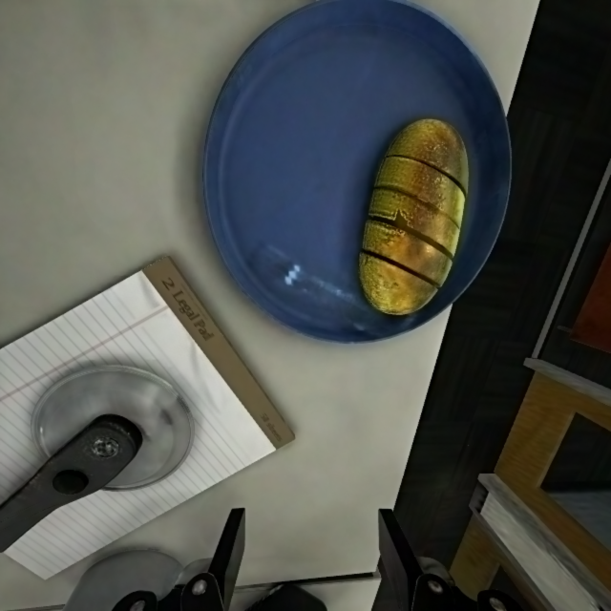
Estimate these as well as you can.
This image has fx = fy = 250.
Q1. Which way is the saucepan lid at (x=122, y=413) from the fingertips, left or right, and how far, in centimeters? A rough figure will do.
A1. left 16 cm

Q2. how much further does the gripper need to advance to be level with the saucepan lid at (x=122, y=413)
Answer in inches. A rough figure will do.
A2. 3 in

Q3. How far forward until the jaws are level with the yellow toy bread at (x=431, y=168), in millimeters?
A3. 24 mm

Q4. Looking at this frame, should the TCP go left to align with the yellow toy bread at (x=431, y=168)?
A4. no

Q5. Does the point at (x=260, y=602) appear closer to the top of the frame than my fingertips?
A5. no

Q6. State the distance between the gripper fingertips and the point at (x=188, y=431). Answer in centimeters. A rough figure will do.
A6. 14 cm

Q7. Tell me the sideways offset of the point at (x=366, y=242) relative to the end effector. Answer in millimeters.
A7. right 48 mm

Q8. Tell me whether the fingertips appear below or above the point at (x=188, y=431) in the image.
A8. below

